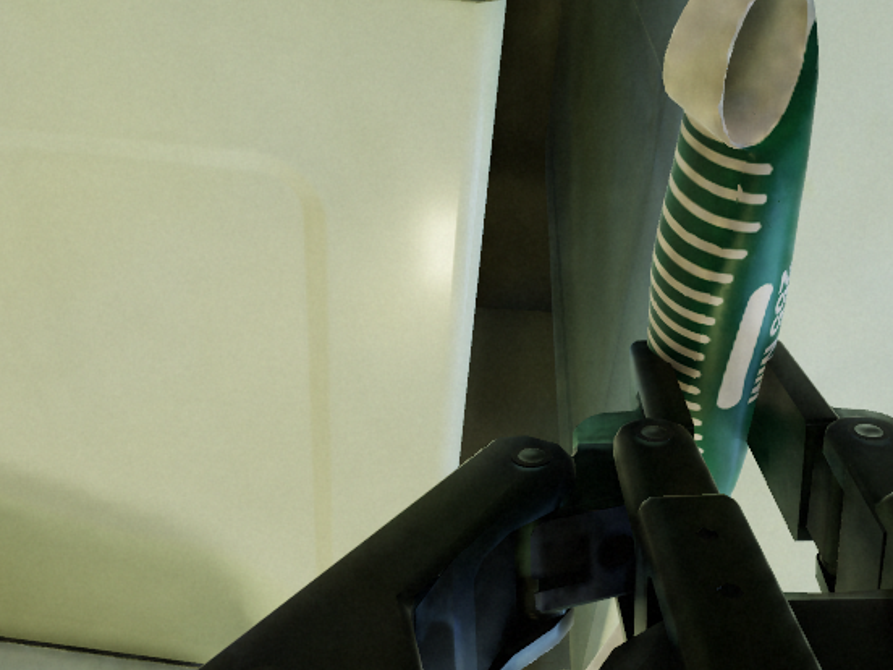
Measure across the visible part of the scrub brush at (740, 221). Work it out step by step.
Physical size ~ 2.3 cm
Endpoints: (662, 212), (797, 228)
Apparent size = sqrt((797 - 662)**2 + (228 - 212)**2) = 136 px
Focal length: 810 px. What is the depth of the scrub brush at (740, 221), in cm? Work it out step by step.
Distance = focal length * physical size / apparent size = 810 * 2.3 / 136 = 13.7 cm
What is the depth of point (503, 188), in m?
1.354
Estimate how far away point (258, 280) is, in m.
0.230
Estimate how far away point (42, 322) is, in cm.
23.7
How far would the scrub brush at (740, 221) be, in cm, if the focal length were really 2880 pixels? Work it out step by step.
Distance = focal length * physical size / apparent size = 2880 * 2.3 / 136 = 48.7 cm
